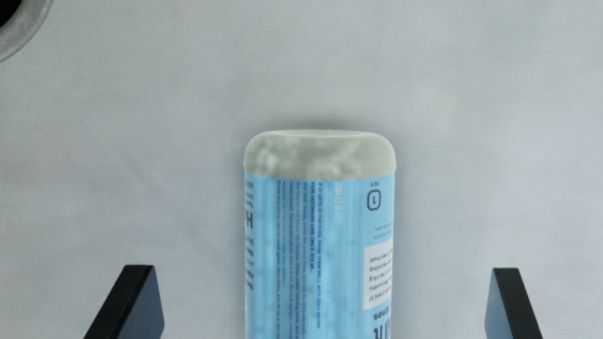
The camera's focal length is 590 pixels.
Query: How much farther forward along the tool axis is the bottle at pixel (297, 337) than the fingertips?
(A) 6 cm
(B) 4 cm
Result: (B)
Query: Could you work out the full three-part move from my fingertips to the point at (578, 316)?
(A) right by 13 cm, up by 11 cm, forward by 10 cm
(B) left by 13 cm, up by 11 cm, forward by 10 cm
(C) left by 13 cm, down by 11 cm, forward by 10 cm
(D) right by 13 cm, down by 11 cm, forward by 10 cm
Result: (D)
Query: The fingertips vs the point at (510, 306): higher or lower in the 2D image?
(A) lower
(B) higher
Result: (B)
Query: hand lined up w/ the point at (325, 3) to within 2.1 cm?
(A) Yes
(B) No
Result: (B)
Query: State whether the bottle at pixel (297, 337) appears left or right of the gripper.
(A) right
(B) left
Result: (B)
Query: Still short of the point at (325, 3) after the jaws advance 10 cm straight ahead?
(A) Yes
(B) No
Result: (A)
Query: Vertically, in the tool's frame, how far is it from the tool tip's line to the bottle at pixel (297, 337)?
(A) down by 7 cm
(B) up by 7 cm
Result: (A)
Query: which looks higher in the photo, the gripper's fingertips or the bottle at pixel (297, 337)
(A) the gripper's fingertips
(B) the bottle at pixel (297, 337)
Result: (A)
